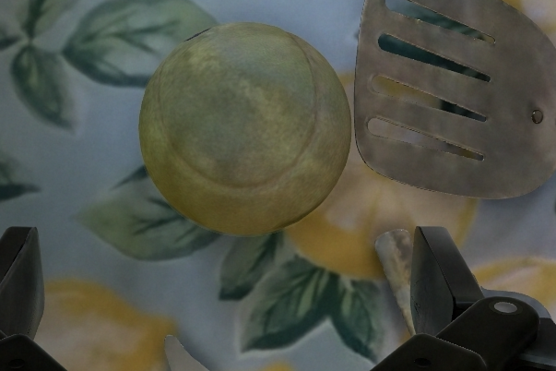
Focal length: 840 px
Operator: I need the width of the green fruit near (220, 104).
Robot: 6 cm
